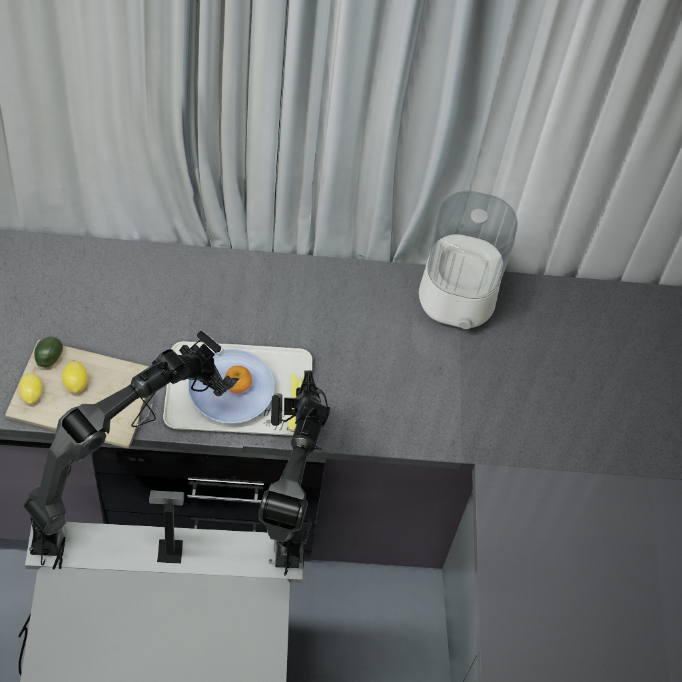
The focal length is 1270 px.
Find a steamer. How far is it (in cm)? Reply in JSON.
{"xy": [437, 308], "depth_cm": 335.0}
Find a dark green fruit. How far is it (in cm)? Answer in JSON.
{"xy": [45, 359], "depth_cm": 319.6}
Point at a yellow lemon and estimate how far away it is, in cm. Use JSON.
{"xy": [73, 371], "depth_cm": 316.4}
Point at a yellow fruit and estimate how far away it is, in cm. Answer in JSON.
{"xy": [30, 393], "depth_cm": 313.8}
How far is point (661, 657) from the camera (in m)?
2.97
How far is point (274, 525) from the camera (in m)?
2.78
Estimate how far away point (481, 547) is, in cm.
308.3
